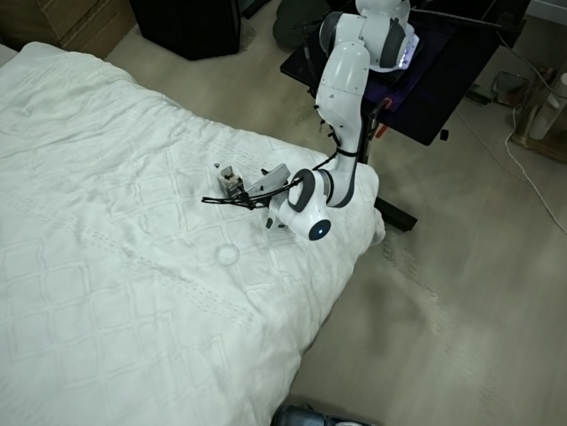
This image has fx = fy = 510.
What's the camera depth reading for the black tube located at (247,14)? 9.7 feet.
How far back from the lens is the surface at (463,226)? 7.6 feet.
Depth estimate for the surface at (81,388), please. 4.4 feet.
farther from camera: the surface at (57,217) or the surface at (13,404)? The surface at (57,217).
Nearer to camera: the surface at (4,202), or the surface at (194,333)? The surface at (194,333).
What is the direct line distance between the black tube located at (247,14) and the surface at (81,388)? 7.6 feet.
